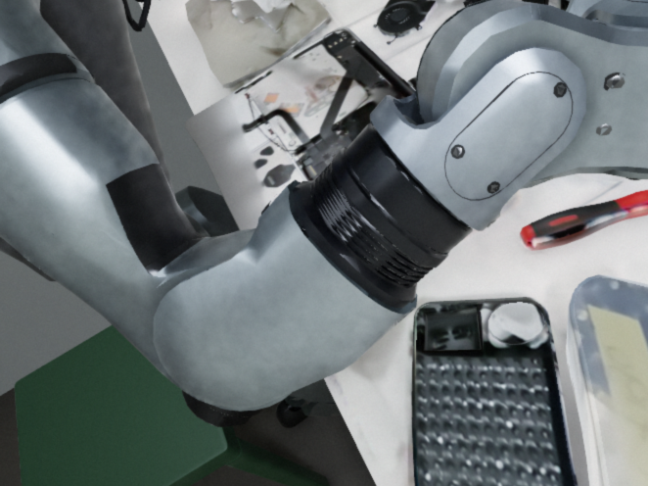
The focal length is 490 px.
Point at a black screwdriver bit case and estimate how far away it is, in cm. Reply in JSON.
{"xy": [473, 357], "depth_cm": 34.6}
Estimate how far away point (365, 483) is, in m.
1.069
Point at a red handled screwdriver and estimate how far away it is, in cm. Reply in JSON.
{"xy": [531, 235], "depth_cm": 39.4}
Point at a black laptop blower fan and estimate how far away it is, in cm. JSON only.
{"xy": [413, 14], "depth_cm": 61.3}
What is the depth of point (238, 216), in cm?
50.9
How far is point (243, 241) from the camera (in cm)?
21.1
